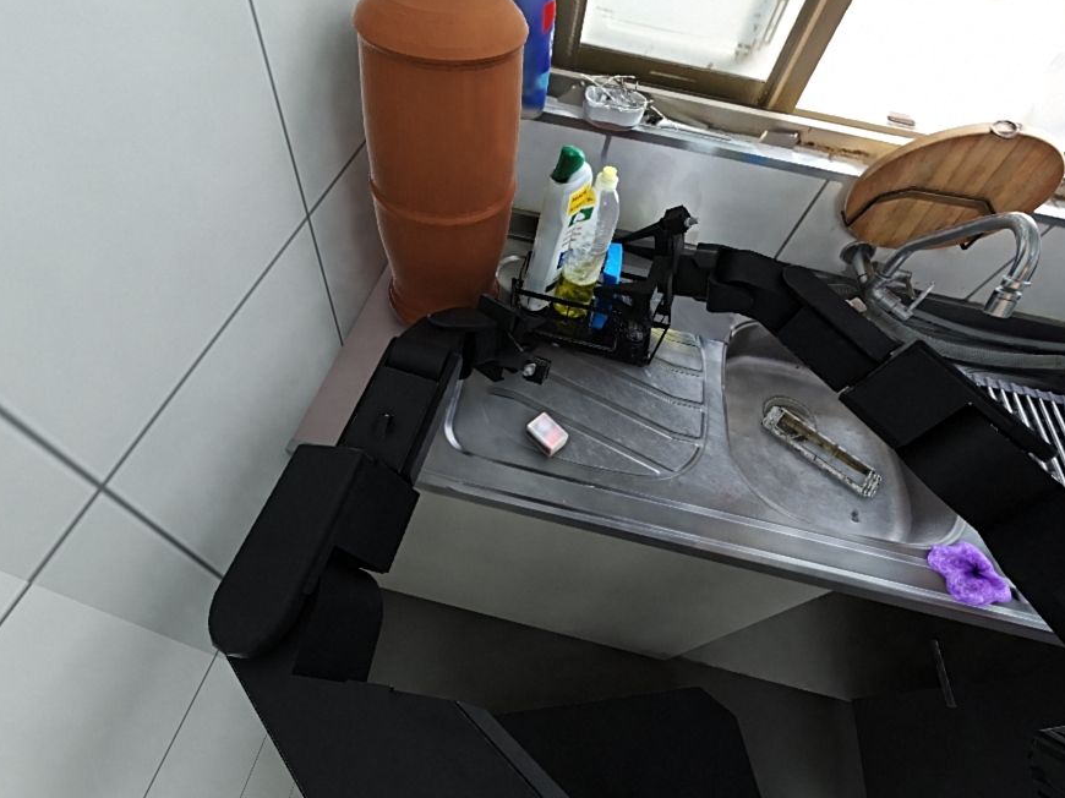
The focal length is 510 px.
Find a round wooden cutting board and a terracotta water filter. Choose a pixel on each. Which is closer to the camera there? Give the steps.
Round wooden cutting board: at (975, 159), depth ≈ 64.9 cm
Terracotta water filter: at (444, 125), depth ≈ 52.6 cm
Compare the depths: 52.6 < 64.9
Closer: terracotta water filter
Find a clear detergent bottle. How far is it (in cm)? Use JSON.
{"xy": [586, 229], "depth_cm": 66.4}
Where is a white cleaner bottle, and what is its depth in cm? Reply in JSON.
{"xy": [555, 241], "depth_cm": 68.9}
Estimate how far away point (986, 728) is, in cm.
90.8
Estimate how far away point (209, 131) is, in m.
0.403
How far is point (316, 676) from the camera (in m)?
0.374
